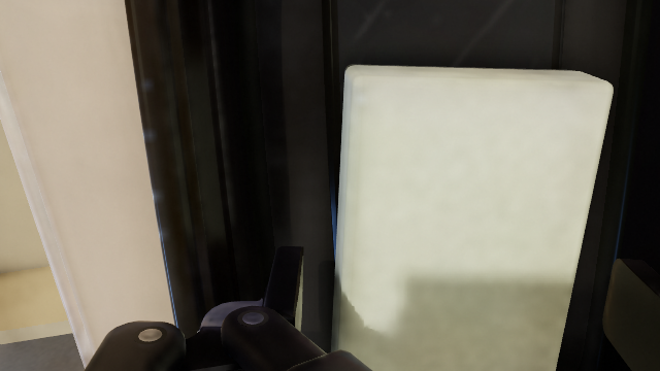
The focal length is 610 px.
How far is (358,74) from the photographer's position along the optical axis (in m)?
0.15

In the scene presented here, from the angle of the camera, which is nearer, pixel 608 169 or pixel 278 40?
pixel 278 40

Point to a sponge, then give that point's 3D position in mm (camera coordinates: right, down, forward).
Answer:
[492,261], at (44, 20, 164)

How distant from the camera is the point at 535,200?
6.26 inches

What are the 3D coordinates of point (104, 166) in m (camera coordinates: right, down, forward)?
(-0.063, -0.005, 0.170)

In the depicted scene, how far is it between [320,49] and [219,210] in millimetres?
52

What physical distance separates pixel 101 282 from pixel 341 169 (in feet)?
0.27

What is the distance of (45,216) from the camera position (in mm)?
209

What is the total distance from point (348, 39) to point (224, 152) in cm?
4.6

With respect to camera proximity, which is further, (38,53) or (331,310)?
(331,310)

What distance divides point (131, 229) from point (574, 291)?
14.1 cm

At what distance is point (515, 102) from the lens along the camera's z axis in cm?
14.9

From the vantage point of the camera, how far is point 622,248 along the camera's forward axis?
7.45 inches

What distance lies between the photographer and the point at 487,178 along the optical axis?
0.510ft

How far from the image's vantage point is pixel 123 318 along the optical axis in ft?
0.61

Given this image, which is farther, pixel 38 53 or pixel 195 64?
pixel 38 53

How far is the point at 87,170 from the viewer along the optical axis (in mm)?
170

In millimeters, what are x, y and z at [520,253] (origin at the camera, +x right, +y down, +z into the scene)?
(51, 18, 164)
